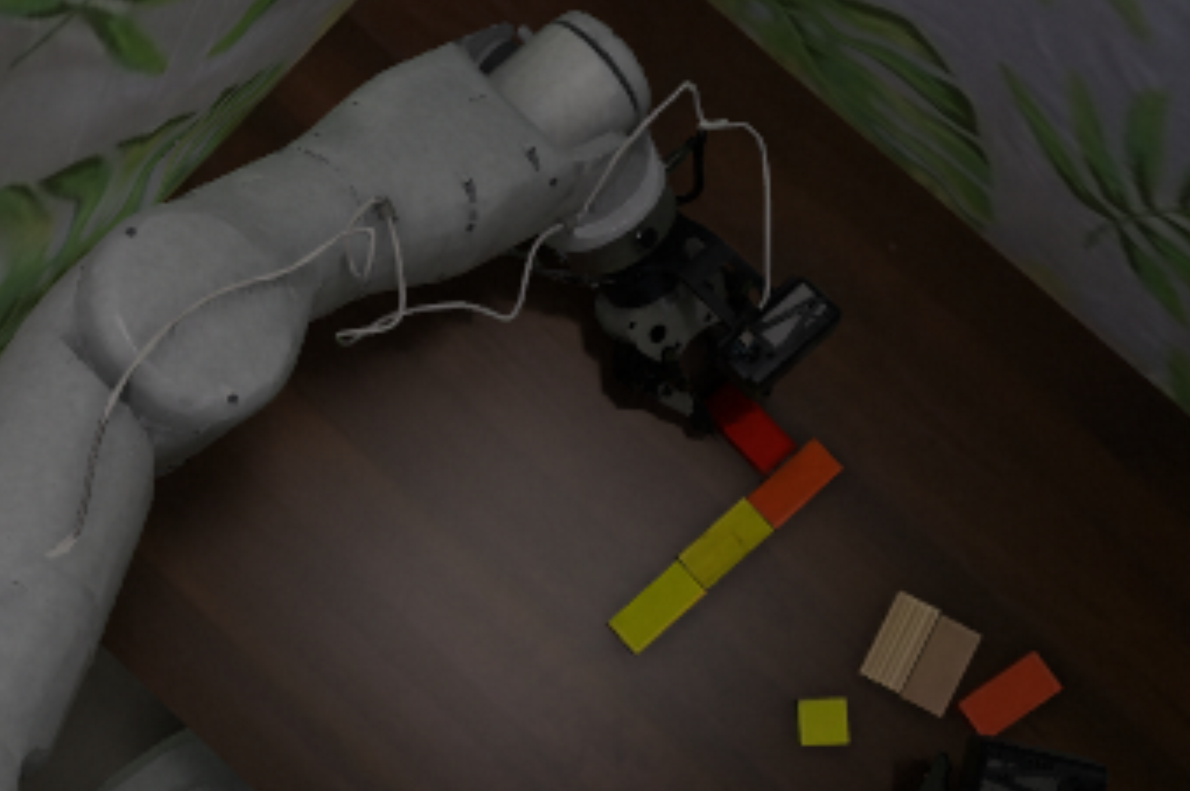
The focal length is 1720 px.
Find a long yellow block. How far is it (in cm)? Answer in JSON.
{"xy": [733, 526], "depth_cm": 111.8}
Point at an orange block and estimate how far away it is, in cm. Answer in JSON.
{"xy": [806, 481], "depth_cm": 111.9}
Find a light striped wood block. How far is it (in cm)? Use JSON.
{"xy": [887, 642], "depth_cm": 110.6}
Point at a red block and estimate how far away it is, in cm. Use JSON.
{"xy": [747, 432], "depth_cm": 111.6}
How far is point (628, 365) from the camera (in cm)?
106.3
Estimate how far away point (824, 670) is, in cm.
112.0
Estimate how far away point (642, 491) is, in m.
1.139
